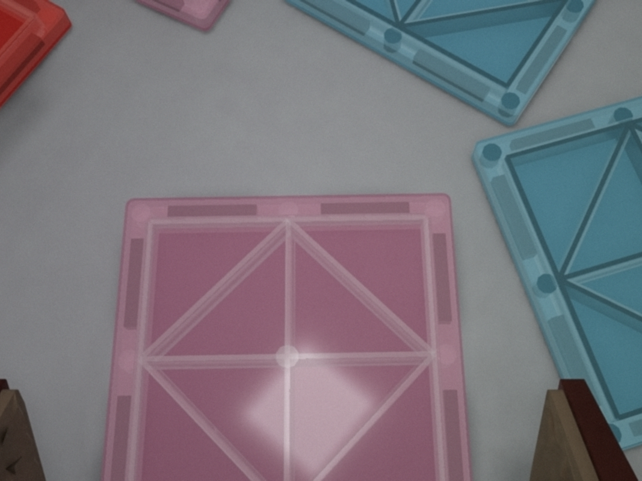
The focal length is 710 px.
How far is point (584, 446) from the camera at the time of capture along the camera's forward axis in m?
0.092

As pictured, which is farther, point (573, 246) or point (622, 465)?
point (573, 246)

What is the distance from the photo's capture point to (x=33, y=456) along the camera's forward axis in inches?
4.22

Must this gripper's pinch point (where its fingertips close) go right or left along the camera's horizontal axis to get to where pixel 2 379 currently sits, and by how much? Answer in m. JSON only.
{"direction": "left", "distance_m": 0.040}

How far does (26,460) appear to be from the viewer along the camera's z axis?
4.13 inches

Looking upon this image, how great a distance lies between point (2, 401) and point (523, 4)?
5.89 inches

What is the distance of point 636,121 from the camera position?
0.169 metres

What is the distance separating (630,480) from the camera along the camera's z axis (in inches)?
3.38

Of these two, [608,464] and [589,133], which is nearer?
[608,464]

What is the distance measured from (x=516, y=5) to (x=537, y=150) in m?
0.041

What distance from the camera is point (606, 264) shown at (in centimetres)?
15.7

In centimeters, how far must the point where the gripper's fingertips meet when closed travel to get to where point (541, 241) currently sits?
8.1

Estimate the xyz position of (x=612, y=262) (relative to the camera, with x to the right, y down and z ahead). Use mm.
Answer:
(65, 5, 157)

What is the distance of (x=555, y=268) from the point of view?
157mm

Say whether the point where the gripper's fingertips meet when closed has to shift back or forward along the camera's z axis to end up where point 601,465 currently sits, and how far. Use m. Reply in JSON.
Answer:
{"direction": "back", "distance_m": 0.020}

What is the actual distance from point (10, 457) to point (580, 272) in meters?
0.117

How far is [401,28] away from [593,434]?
0.387ft

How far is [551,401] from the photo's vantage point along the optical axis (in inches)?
3.92

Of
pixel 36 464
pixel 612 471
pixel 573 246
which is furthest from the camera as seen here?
pixel 573 246

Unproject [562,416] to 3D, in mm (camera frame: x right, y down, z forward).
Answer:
(33, 24, 96)

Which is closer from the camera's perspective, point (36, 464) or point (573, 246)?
point (36, 464)

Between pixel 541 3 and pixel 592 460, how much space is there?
0.423ft

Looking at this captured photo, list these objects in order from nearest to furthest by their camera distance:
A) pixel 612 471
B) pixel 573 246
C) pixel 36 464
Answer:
pixel 612 471, pixel 36 464, pixel 573 246

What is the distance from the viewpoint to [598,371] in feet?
0.488

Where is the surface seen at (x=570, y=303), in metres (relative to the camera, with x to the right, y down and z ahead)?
(0.054, 0.014, 0.154)

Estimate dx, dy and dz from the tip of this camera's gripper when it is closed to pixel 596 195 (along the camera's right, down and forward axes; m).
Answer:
(0.069, -0.041, 0.054)
